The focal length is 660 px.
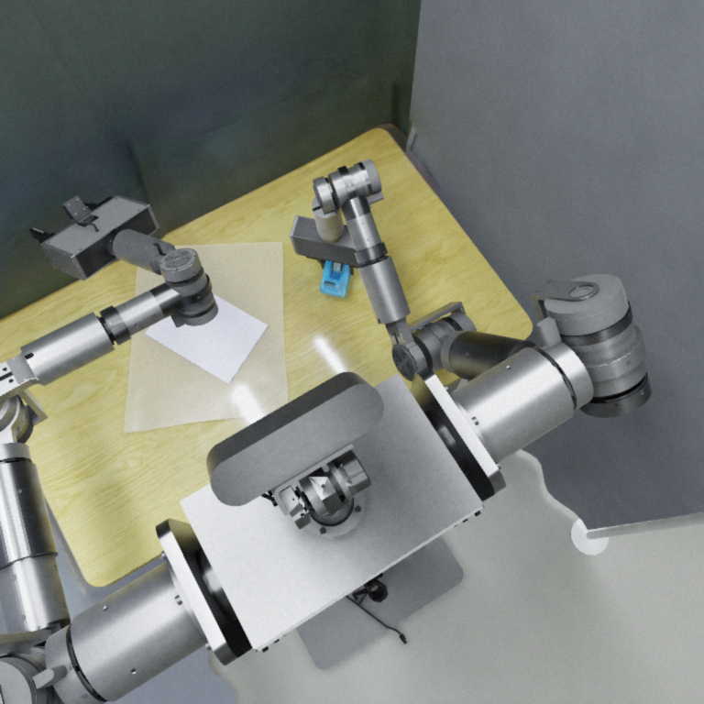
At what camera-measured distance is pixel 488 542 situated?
1.948 metres

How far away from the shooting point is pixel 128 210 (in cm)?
102.1

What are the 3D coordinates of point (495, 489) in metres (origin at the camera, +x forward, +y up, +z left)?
(0.717, -0.149, -0.156)

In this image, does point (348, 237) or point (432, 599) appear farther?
point (432, 599)

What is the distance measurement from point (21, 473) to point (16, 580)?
5.19 inches

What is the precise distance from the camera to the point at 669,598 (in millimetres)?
1892

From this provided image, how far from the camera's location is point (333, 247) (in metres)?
1.223

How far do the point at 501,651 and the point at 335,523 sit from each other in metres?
1.426

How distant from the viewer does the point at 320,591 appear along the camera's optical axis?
2.169 ft

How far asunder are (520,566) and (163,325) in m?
1.242

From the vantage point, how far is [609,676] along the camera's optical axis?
1.831 m

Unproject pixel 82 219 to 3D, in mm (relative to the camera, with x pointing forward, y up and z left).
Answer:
(1018, 204, 414)

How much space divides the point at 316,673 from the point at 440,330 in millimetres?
1193

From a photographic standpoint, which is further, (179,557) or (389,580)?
(389,580)

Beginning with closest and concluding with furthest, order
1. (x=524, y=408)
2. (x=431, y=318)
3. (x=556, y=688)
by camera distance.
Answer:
(x=524, y=408)
(x=431, y=318)
(x=556, y=688)

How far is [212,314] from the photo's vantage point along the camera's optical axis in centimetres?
96.7

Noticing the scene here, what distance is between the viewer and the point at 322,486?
21.91 inches
